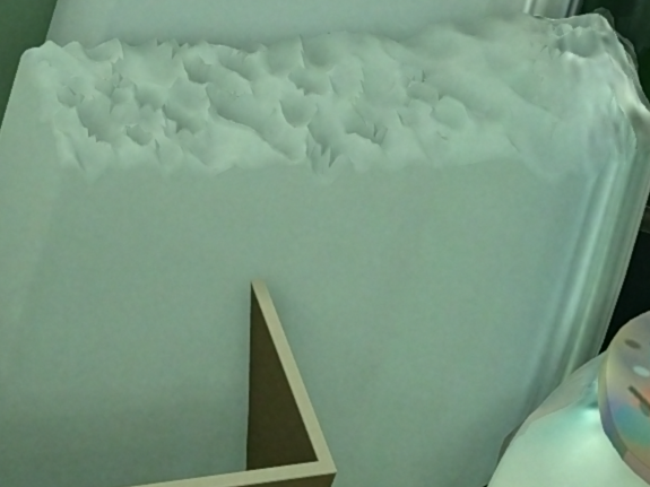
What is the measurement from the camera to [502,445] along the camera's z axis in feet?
2.384

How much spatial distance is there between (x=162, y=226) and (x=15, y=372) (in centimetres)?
8.3

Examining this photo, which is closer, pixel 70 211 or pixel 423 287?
pixel 70 211

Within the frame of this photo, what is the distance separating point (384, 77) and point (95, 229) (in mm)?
130

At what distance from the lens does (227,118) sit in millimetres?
655

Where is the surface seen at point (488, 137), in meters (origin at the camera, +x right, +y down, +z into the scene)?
(0.064, -0.041, 0.660)

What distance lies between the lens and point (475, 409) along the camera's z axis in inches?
28.27

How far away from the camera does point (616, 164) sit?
675 mm

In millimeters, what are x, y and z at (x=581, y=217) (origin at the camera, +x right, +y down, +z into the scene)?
(102, -10, 679)

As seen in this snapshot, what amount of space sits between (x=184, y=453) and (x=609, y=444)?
172 millimetres

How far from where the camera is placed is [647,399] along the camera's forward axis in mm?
665

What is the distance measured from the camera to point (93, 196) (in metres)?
0.630

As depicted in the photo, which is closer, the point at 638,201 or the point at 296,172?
the point at 296,172

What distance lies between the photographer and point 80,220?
0.634m

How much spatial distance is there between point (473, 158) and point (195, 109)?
0.357ft

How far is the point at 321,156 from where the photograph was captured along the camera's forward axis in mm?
649

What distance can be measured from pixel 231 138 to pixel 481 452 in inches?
7.40

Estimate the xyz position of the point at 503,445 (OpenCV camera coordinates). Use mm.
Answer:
(76, 85, 726)

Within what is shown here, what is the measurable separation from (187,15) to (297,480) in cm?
18.5

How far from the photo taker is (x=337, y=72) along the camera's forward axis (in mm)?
667
